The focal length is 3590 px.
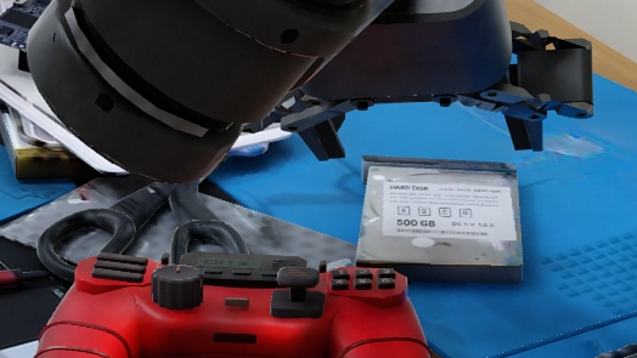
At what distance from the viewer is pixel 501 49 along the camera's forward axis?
1.462 m

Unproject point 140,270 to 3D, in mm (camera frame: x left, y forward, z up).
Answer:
(74, 1501, -38)

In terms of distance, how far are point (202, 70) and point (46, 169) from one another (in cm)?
70.0

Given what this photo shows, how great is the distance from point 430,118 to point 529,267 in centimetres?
16.1

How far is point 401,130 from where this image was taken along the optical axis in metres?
1.741

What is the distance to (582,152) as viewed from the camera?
172.5 centimetres

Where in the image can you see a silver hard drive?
(467, 228)

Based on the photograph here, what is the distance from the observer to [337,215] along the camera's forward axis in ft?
5.438

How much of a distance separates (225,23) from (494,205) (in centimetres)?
68.4

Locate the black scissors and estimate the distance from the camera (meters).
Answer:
(122, 228), 1.617 meters

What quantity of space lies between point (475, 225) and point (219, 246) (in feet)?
0.382

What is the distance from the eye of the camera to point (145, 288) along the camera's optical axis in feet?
4.893

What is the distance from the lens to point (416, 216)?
5.360ft

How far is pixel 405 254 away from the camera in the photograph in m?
1.600

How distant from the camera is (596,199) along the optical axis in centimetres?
167.9

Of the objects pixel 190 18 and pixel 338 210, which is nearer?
pixel 190 18

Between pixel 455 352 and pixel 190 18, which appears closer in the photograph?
pixel 190 18

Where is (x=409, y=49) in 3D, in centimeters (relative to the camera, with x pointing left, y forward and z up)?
(-3.6, 143.5, 5.2)

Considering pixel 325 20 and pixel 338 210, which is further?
pixel 338 210
